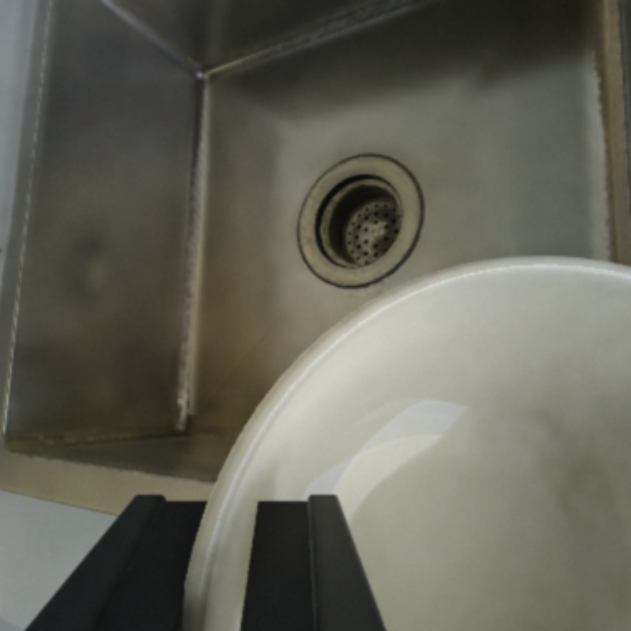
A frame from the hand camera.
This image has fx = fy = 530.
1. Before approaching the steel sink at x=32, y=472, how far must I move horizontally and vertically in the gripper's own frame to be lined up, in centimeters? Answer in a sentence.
Aligning the claw with the steel sink at x=32, y=472 in the end effector's frame takes 16.0 centimeters to the left and 9.5 centimeters down.
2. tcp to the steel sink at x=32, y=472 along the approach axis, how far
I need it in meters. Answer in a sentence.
Counting only the direction the gripper points, the steel sink at x=32, y=472 is ahead of the jaw tips by 0.251 meters.
